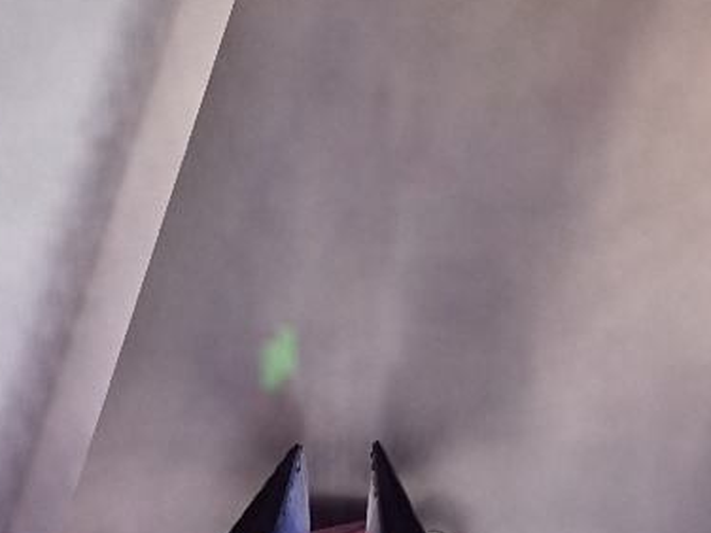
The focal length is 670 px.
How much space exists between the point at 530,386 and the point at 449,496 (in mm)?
22

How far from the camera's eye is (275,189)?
10.5 centimetres

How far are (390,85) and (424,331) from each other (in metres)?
0.039

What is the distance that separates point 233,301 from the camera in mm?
108

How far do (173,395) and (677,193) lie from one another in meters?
0.085

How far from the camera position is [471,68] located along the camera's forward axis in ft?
0.330

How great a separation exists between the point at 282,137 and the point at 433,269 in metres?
0.031

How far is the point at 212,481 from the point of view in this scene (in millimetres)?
112

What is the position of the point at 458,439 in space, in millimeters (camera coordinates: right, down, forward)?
(16, 27, 108)

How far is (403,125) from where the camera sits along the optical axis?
102 mm

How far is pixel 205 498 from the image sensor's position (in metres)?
0.112

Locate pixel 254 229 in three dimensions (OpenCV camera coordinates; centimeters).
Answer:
(-1.6, -0.6, 10.6)

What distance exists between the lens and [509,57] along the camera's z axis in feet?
0.328

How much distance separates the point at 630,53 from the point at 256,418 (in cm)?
8.2

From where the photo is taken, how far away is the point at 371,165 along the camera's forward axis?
104 millimetres

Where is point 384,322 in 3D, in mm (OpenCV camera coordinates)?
(5, 8, 107)

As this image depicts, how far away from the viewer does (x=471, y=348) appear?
0.106 metres
